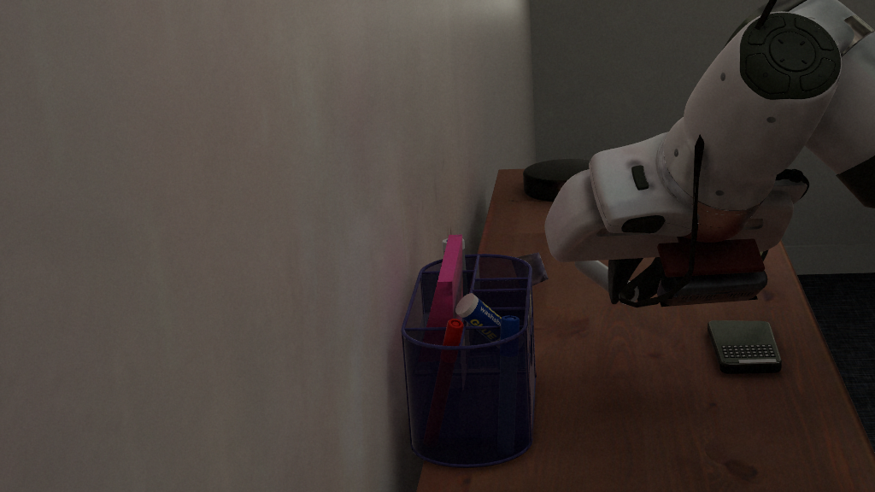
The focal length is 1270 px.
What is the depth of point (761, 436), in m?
1.045
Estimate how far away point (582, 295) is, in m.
1.371
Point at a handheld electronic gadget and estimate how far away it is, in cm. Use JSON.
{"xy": [733, 354], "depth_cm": 117.1}
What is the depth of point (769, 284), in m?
1.366
